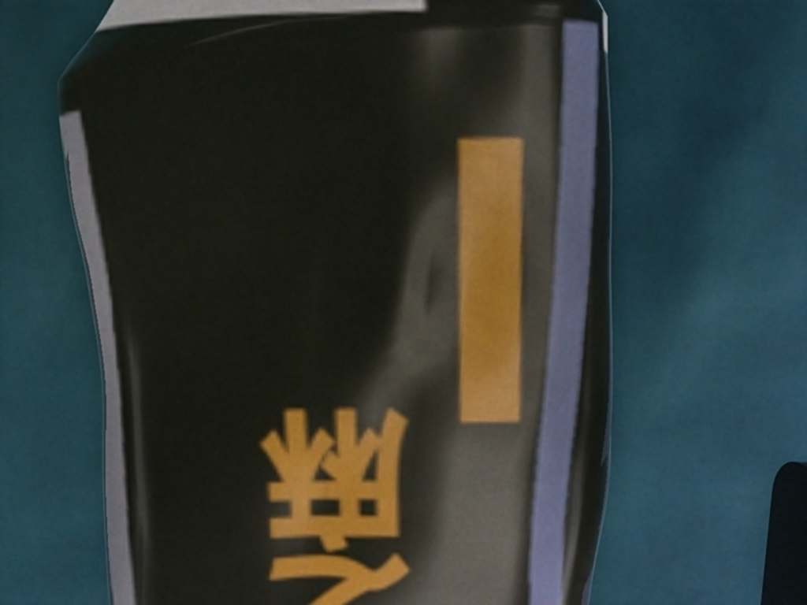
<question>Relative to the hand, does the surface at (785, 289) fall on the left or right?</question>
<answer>Right</answer>
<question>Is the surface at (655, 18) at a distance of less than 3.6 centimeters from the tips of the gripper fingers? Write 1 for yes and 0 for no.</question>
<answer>0</answer>
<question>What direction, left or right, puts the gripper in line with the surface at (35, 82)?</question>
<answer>Left</answer>
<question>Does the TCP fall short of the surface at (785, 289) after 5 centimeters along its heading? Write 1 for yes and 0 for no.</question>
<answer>0</answer>
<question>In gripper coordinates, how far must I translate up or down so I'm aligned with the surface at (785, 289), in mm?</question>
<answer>21 millimeters up</answer>
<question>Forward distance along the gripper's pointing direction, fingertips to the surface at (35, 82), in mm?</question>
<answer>33 millimeters</answer>
